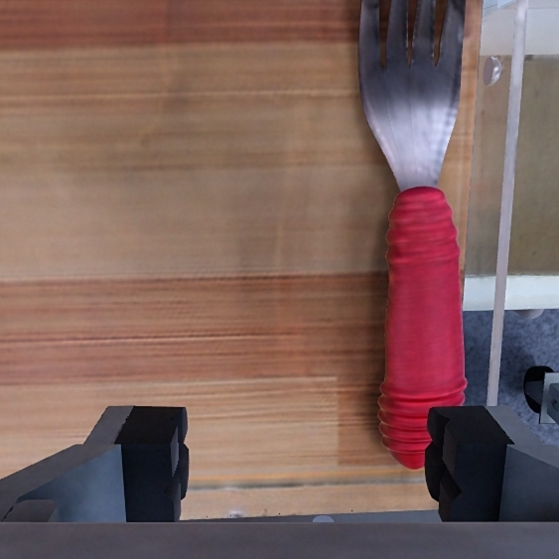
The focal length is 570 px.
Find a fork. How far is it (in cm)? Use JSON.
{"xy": [421, 382], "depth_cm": 14.6}
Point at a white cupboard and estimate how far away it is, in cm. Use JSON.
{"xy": [558, 295], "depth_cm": 23.8}
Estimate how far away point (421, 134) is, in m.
0.142
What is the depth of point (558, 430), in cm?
73.9
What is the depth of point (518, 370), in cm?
71.7
